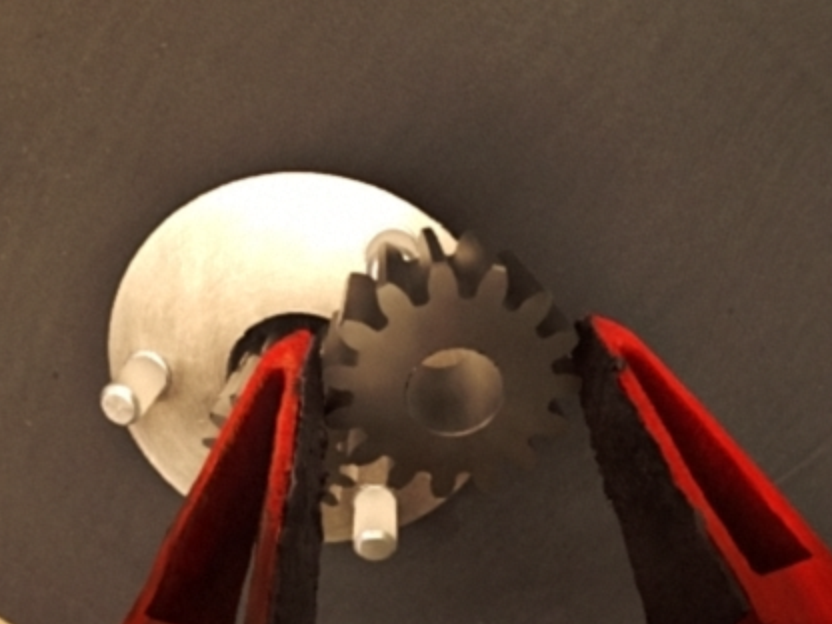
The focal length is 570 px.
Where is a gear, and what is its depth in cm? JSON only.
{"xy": [481, 387], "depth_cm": 9.8}
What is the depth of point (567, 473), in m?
0.20
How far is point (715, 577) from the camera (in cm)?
4.8
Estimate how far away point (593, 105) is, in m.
0.17
